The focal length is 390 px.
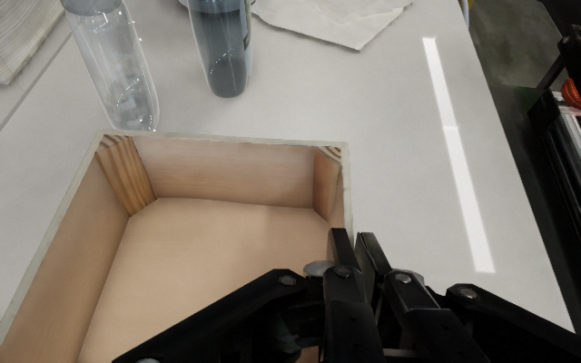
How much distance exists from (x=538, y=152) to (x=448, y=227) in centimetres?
18.6

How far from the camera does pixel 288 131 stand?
35.3 cm

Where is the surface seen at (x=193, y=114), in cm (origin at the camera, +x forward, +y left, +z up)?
(36.0, 9.0, 6.2)

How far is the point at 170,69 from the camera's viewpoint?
0.397 metres

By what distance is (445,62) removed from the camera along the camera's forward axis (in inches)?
16.80

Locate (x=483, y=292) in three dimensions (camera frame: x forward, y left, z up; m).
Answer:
(0.118, -0.059, -0.034)

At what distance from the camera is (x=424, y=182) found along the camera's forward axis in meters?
0.325

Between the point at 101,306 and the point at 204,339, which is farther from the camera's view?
the point at 101,306

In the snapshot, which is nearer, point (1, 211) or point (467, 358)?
point (467, 358)

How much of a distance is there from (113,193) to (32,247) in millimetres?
113

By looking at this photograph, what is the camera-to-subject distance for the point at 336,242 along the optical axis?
0.495ft

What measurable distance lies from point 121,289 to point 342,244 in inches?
5.12

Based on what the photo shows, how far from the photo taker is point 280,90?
15.20 inches

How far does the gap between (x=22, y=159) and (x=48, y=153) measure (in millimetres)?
20

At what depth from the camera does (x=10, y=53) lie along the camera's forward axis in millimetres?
366

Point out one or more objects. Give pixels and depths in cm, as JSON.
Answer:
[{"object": "clear bottle", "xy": [118, 44], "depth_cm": 27.4}, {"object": "dish soap bottle", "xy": [217, 25], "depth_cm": 30.0}]

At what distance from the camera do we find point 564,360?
94 mm

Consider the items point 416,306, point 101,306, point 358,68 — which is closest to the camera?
point 416,306
